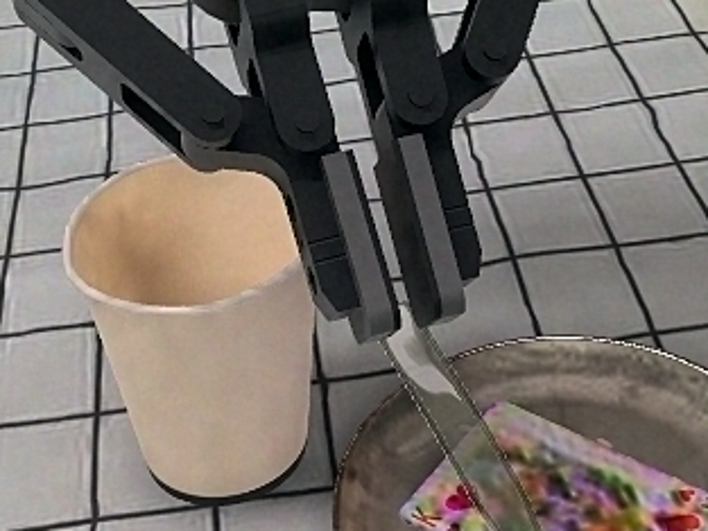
less depth (pixel (396, 236) vs pixel (182, 464)): pixel (396, 236)
real distance pixel (396, 236) to pixel (134, 186) (inches): 5.3
pixel (308, 96) camera depth (inches): 10.2
distance camera to pixel (487, 349) (inches): 16.2
estimated depth of pixel (134, 186) (inches): 15.1
